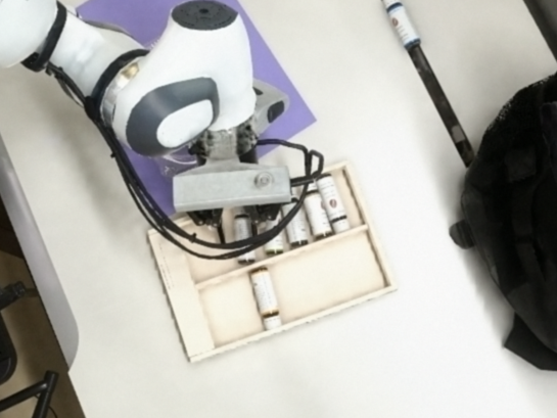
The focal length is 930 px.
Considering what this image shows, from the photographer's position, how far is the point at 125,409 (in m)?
1.22

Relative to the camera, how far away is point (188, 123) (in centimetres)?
97.1

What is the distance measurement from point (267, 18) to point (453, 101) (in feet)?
0.91

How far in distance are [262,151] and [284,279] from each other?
0.17m

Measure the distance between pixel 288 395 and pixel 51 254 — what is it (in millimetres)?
369

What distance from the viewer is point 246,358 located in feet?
4.00

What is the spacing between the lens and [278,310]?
121.0 cm

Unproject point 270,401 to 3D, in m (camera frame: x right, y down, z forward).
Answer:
(-0.011, 0.248, 1.209)

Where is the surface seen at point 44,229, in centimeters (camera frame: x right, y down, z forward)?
(-31.9, 2.8, 126.0)

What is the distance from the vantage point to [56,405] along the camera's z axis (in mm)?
1934

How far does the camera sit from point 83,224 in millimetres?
1258

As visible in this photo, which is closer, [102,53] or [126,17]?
[102,53]

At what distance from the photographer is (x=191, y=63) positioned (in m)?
0.96

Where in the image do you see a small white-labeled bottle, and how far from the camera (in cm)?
(327, 187), 122.3 cm

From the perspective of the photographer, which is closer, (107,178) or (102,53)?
(102,53)

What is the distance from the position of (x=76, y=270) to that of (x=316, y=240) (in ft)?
1.07

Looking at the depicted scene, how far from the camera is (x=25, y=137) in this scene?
50.49 inches

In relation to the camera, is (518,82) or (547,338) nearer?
(547,338)
